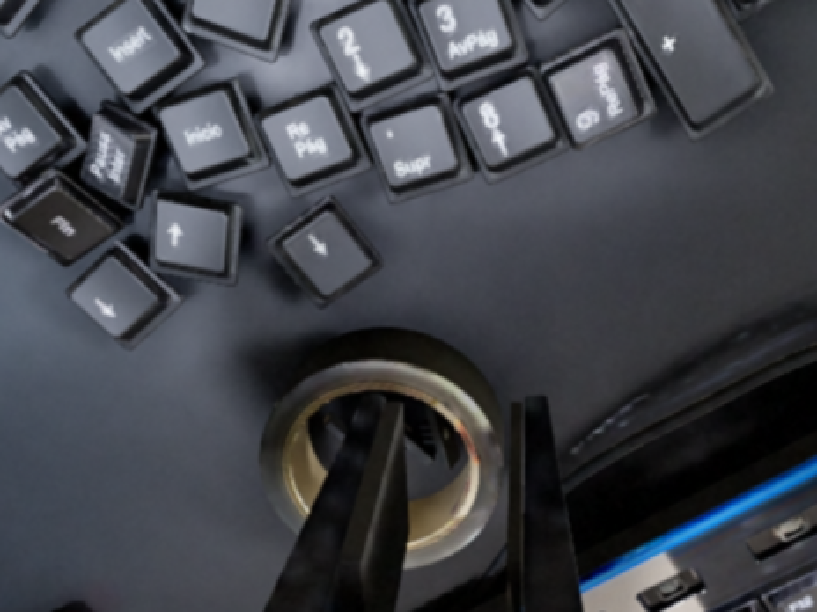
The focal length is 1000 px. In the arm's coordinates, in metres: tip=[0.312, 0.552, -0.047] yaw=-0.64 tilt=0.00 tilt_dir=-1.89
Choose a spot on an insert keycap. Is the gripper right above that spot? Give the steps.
Insert keycap: at (125, 43)
Going straight down, the gripper lands at: (463, 416)
Offset right in the image ≈ -0.061 m
Offset up in the image ≈ 0.072 m
Image right, in the arm's axes = (cos(yaw), sin(yaw)) = (cos(-0.64), sin(-0.64)) = (0.802, -0.597)
Image up, in the arm's axes = (-sin(yaw), cos(yaw)) = (0.597, 0.802)
Move = offset right * image right + offset up * image up = -0.061 * (0.802, -0.597) + 0.072 * (0.597, 0.802) = (-0.006, 0.094) m
Target = tip + move = (0.312, 0.552) + (-0.006, 0.094) = (0.306, 0.646) m
Distance to move = sqrt((-0.006)^2 + 0.094^2) = 0.094 m
Lined up (within 0.02 m)? 0.094 >= 0.02, so no
